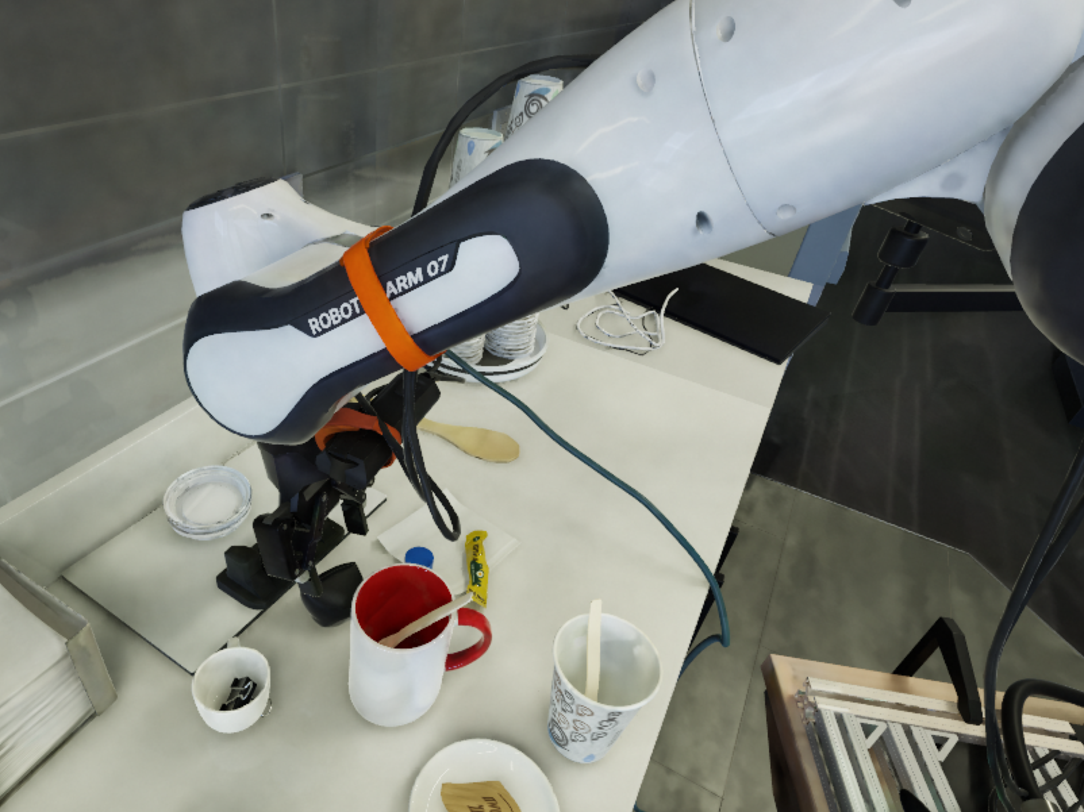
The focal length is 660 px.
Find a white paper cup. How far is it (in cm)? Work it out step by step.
Location: (577, 742)
Edges: (601, 759), (611, 614)
Size in the image = √((611 - 601)² + (759 - 614)²) = 145 px
True size ≈ 12.6 cm
Distance = focal length × true size / size in the image = 660 × 12.6 / 145 = 57.4 cm
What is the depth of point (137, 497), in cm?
74.3
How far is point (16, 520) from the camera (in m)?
0.620
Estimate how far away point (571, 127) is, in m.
0.270
